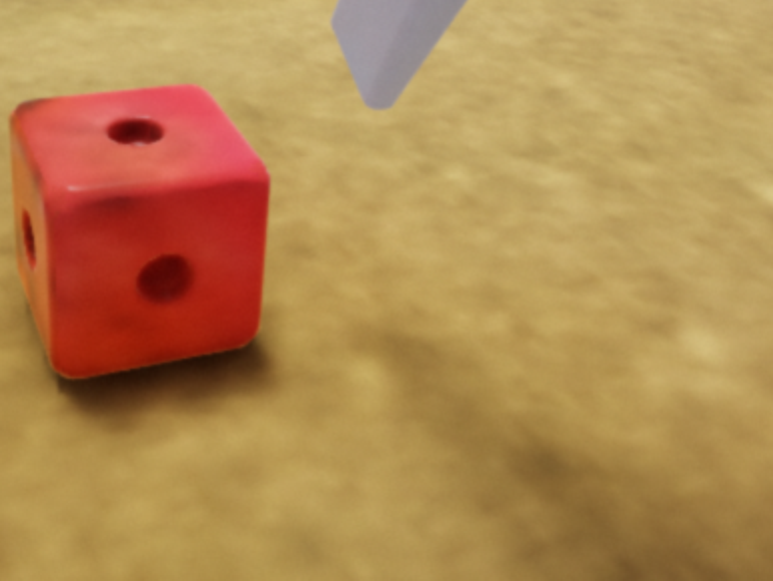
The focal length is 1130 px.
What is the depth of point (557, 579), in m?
0.15
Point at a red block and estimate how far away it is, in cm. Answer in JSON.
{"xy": [95, 203], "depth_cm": 15.7}
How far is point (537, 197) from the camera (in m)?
0.23
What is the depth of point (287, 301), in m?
0.20
